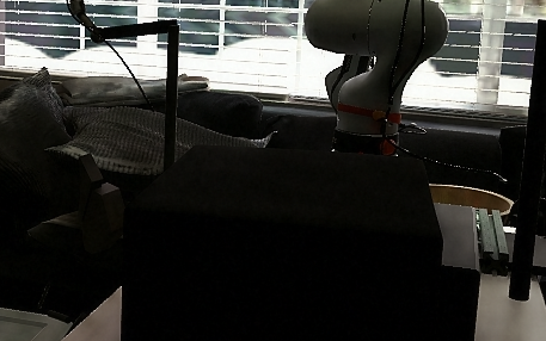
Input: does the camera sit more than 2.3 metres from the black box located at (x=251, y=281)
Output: no
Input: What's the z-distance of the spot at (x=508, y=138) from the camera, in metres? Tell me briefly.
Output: The depth of the spot at (x=508, y=138) is 2.39 metres.
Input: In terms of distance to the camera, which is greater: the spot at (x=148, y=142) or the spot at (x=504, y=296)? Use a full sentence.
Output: Given the spot at (x=148, y=142) and the spot at (x=504, y=296), the farther one from the lens is the spot at (x=148, y=142).
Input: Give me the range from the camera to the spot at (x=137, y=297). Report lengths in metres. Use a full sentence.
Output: The camera sees the spot at (x=137, y=297) at a depth of 1.01 metres.
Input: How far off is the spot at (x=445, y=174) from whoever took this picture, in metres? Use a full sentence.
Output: Measured from the camera, the spot at (x=445, y=174) is 2.36 metres away.
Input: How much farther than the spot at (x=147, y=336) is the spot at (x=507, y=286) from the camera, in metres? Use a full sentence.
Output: Depth-wise, the spot at (x=507, y=286) exceeds the spot at (x=147, y=336) by 0.36 metres.
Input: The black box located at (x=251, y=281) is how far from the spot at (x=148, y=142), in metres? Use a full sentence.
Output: The distance separating the spot at (x=148, y=142) and the black box located at (x=251, y=281) is roughly 1.07 metres.
